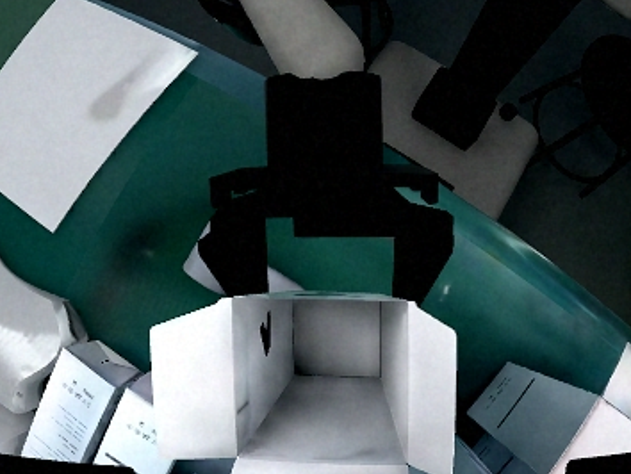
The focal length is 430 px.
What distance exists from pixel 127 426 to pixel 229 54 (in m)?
1.18

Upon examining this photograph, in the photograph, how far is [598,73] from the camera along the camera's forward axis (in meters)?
0.74

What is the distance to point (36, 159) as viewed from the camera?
17.83 inches

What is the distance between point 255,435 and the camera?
0.19 metres

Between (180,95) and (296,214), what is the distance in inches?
13.45

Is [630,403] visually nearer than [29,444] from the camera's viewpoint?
No

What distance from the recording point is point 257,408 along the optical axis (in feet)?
0.67

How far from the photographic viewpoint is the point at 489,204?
0.97 m

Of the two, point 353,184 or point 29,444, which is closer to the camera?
point 353,184

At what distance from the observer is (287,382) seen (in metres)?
0.30

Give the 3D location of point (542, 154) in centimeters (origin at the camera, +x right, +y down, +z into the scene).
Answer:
(59.2, -22.9, 101.7)

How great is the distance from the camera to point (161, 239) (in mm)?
438

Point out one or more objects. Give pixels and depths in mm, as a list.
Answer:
- white box (583, 419): 235 mm

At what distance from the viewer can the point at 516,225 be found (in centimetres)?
116.4

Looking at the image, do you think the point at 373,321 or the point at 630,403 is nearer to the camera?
the point at 373,321

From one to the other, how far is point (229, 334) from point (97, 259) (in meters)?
0.34

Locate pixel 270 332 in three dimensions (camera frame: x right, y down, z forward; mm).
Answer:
(-27, 55, 246)

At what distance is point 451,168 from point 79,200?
2.645ft
